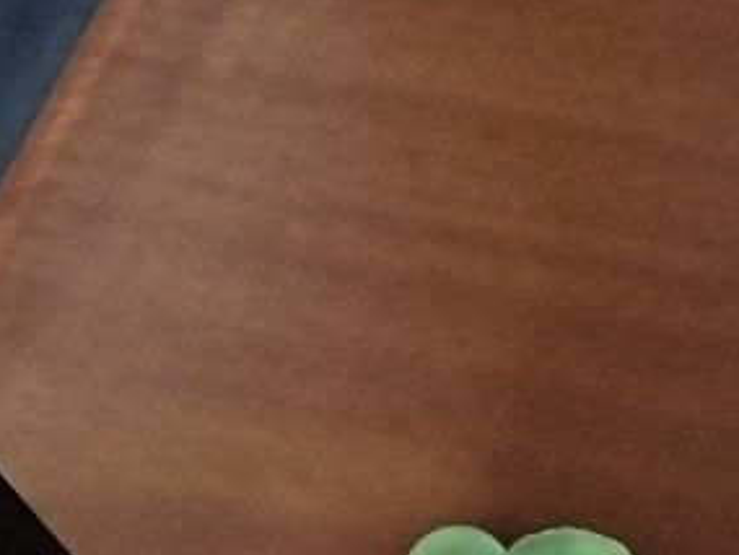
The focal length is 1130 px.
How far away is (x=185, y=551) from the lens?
0.127 metres

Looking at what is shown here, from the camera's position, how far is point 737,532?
4.79 inches

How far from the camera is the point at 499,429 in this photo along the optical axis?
132mm

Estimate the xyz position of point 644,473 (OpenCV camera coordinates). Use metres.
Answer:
(0.032, 0.023, 0.127)

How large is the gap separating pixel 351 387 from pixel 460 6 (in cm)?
6.9

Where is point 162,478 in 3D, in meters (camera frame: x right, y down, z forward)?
(-0.023, 0.023, 0.132)

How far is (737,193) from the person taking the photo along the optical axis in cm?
15.0

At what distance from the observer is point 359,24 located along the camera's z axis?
174mm

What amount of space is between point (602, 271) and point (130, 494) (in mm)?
64

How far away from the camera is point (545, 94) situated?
0.163 metres

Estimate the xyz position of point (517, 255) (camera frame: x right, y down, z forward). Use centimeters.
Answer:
(1.9, -0.3, 14.7)

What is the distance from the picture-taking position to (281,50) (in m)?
0.172

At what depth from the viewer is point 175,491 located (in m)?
0.131

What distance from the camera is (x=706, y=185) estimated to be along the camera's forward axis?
0.151 metres
